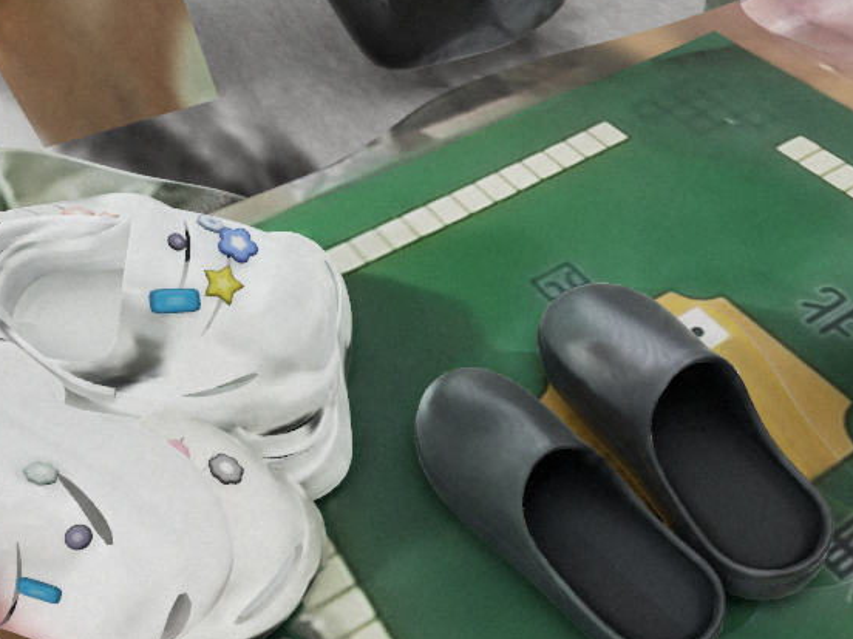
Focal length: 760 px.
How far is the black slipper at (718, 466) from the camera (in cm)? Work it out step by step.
Real span: about 28.5 cm
Edges: (569, 290), (812, 578)
Span in the image = sqrt((812 - 569)^2 + (578 - 290)^2) = 377 px
Distance from the camera = focal length * real span / span in the image = 760 * 28.5 / 377 = 57.5 cm
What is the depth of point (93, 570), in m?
0.413
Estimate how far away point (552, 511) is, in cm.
55.4
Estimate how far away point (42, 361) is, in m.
0.497
